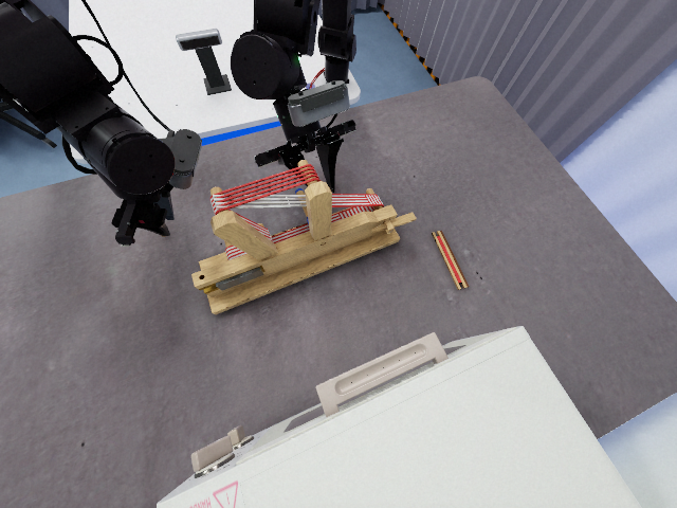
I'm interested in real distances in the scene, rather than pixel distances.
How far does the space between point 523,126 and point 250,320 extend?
2.529 ft

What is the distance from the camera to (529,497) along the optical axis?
0.213 meters

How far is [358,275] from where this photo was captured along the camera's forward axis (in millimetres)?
494

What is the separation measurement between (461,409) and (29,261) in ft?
2.345

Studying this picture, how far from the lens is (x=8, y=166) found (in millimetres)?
1464

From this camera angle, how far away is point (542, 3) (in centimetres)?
111.5

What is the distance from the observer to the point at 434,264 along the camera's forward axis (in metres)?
0.509

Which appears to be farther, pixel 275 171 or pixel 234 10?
pixel 234 10

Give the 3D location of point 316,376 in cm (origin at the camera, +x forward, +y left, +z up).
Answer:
(42.5, 3.4, -19.3)

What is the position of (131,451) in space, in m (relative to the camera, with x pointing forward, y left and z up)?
(0.378, 0.291, -0.278)

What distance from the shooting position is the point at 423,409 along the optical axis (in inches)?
9.26

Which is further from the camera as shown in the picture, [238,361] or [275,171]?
[275,171]

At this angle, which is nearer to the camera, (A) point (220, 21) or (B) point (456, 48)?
(A) point (220, 21)

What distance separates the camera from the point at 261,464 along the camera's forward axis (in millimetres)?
215

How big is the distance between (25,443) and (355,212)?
1.948ft

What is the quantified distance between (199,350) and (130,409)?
0.383 feet

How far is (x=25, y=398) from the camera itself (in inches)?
15.67
